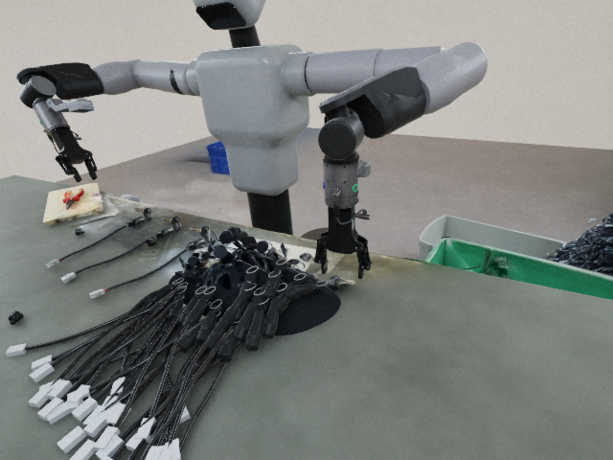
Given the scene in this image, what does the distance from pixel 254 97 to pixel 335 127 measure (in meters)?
0.42

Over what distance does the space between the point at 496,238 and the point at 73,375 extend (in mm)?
2024

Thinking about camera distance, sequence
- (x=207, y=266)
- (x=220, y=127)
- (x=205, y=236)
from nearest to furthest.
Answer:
(x=207, y=266)
(x=205, y=236)
(x=220, y=127)

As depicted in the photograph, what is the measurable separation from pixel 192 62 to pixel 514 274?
1.13 metres

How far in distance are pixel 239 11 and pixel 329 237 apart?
54.0cm

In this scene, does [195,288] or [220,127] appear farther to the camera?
[220,127]

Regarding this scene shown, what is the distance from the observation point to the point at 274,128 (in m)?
0.87

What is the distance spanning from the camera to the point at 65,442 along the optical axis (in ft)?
1.40

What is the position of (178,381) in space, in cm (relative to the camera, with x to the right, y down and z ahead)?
(-18.1, 21.5, 49.7)

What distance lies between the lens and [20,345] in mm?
583

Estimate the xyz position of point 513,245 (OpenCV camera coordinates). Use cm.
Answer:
(113.4, 8.6, 191.4)

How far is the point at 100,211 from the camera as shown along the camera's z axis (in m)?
1.08

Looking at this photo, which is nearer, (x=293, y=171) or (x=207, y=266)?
(x=207, y=266)

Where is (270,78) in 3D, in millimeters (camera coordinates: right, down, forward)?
(-84, -355, 819)

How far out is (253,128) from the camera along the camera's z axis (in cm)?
89.1

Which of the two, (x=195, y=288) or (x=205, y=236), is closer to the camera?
(x=195, y=288)

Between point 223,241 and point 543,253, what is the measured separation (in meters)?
1.82

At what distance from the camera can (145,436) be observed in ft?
1.40

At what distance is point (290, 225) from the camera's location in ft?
3.69

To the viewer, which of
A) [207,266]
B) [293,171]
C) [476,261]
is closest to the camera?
[207,266]

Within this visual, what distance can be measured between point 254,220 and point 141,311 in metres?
0.52

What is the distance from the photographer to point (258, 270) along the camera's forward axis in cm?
63.7

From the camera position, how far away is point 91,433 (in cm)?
43.5
